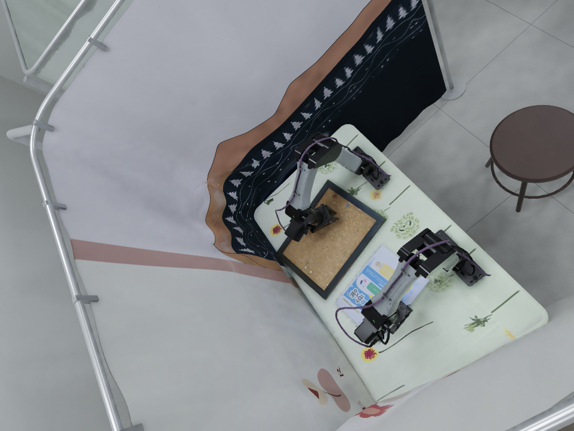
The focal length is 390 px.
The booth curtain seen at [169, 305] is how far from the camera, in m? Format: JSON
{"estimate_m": 0.89}
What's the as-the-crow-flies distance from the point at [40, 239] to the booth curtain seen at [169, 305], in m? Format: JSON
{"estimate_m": 1.56}
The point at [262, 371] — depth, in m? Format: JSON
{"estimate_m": 1.01}
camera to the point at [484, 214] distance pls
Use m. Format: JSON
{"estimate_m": 2.03}
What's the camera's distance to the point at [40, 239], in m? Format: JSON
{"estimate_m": 2.02}
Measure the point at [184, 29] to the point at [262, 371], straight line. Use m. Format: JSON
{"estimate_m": 0.91}
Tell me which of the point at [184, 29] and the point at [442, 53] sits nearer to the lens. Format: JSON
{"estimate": "point at [184, 29]"}
